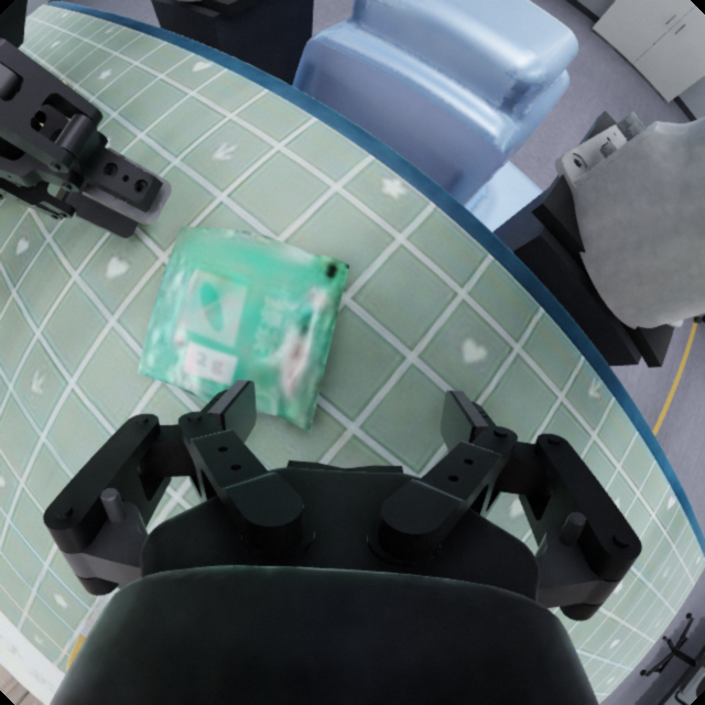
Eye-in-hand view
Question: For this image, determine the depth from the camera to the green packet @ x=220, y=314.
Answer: 16.7 centimeters

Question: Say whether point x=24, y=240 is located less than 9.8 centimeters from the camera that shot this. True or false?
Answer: False

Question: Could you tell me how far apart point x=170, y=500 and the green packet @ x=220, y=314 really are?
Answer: 11.2 centimeters

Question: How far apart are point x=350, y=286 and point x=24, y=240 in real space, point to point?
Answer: 25.2 centimeters

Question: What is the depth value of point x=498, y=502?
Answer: 18.4 centimeters

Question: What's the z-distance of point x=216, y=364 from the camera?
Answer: 16.7 centimeters

